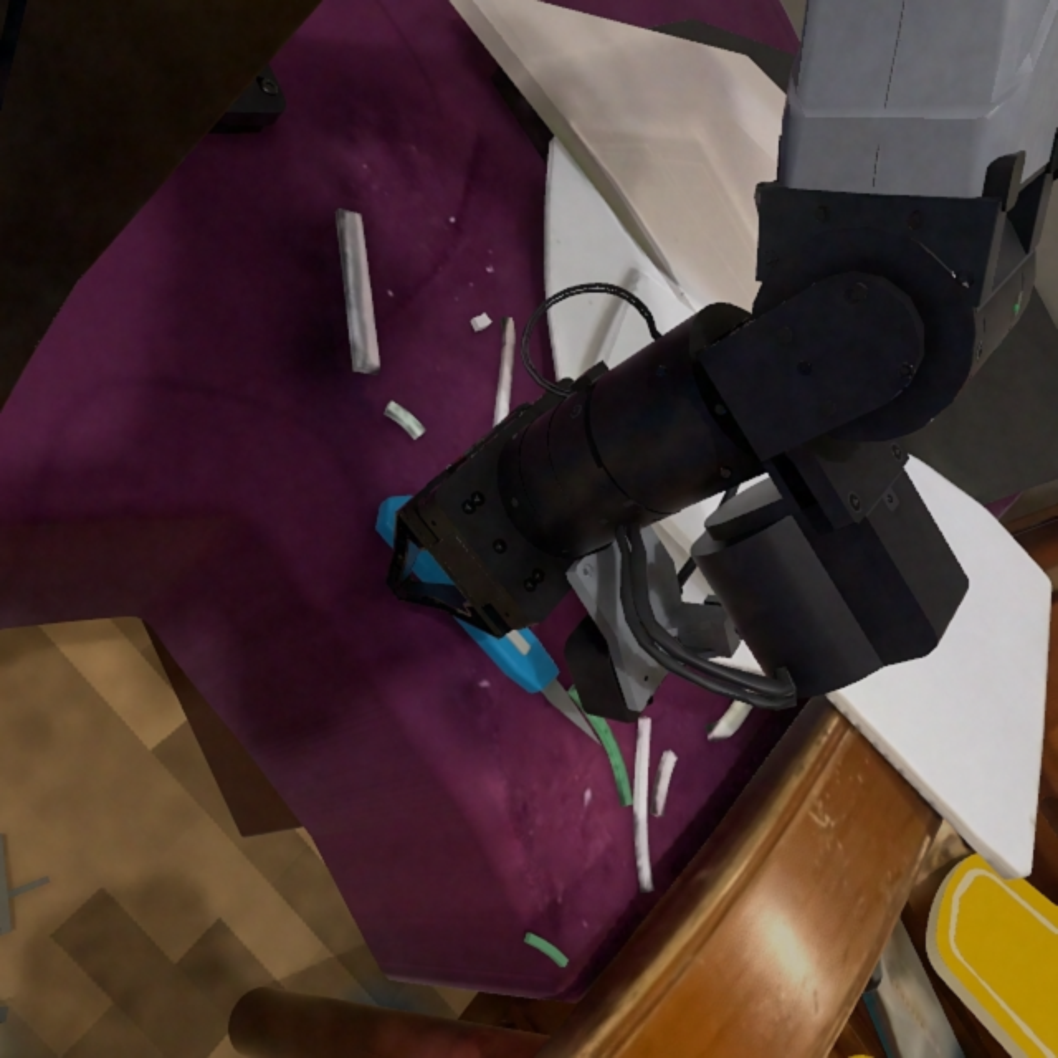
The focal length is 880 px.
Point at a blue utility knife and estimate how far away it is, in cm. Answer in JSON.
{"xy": [506, 653], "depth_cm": 46.2}
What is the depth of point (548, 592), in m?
0.34
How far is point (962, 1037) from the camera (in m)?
0.88
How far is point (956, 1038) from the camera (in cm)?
84.9
